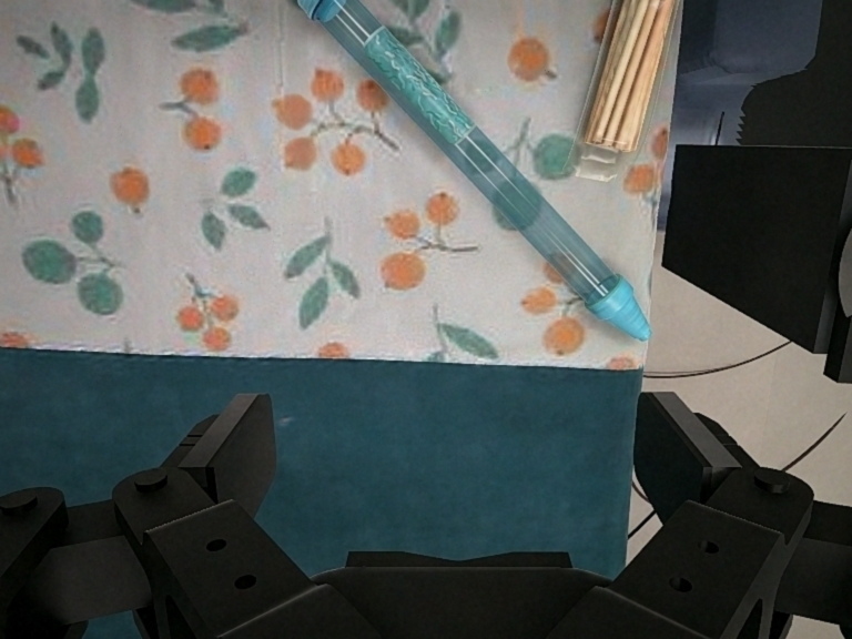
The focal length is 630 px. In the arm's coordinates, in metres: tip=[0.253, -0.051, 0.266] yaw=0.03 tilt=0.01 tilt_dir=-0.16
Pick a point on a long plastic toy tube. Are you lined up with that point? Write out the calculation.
Long plastic toy tube: pixel (503, 189)
Going straight down, the gripper lands at: (444, 240)
Gap right in the image ≈ 0.036 m
Gap up in the image ≈ 0.036 m
Image right, in the arm's axes = (cos(yaw), sin(yaw)) = (cos(0.03), sin(0.03)) = (1.000, 0.030)
Image up, in the arm's axes = (-sin(yaw), cos(yaw)) = (-0.030, 1.000)
Move = gap right × image right + gap up × image up = 0.036 × (1.000, 0.030) + 0.036 × (-0.030, 1.000) = (0.035, 0.037) m
Goal = tip + move = (0.253, -0.051) + (0.035, 0.037) = (0.288, -0.014) m
Distance to move = √(0.035² + 0.037²) = 0.051 m
Lined up (within 0.02 m)? 0.051 ≥ 0.02, so no
